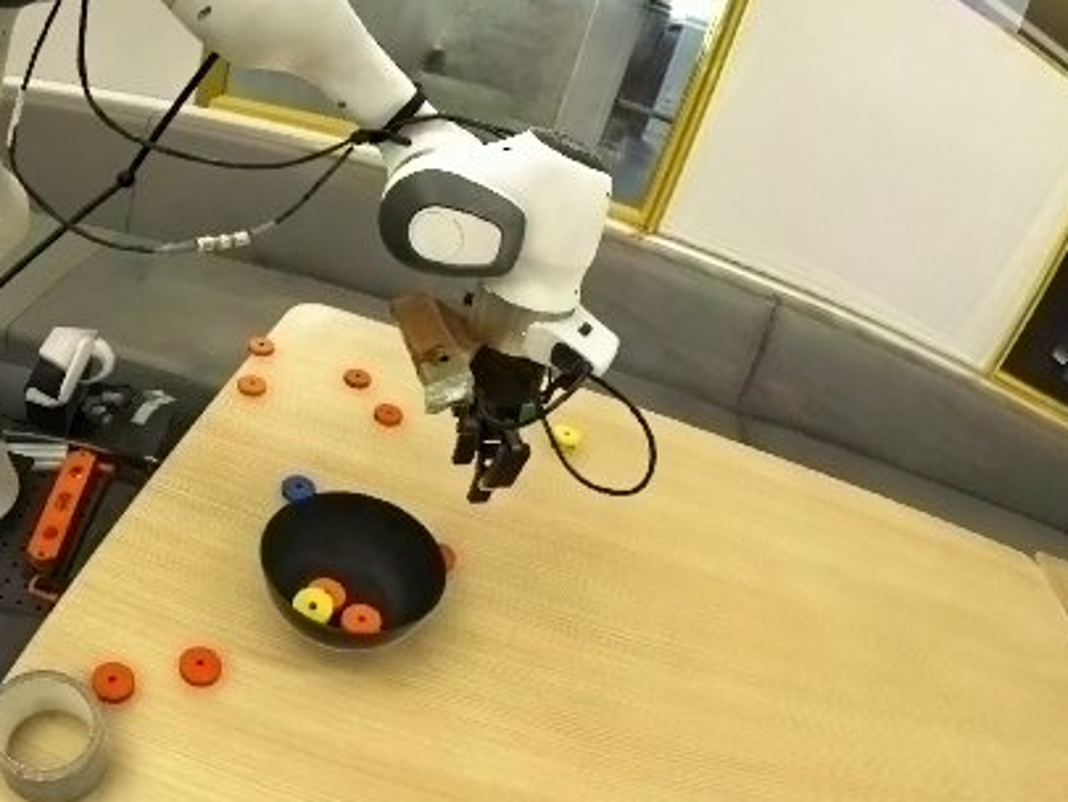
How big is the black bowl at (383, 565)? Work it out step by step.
Physical span: about 17.0 cm
Edges: (261, 571), (445, 571)
Apparent span = 445 - 261 = 184 px
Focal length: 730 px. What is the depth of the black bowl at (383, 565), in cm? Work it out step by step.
Distance from the camera = focal length * physical span / apparent span = 730 * 17.0 / 184 = 67.4 cm
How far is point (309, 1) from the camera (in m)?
0.44
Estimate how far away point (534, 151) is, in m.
0.51
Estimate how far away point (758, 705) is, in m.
0.70
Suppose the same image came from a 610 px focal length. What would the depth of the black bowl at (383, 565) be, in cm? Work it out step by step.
Distance from the camera = focal length * physical span / apparent span = 610 * 17.0 / 184 = 56.4 cm
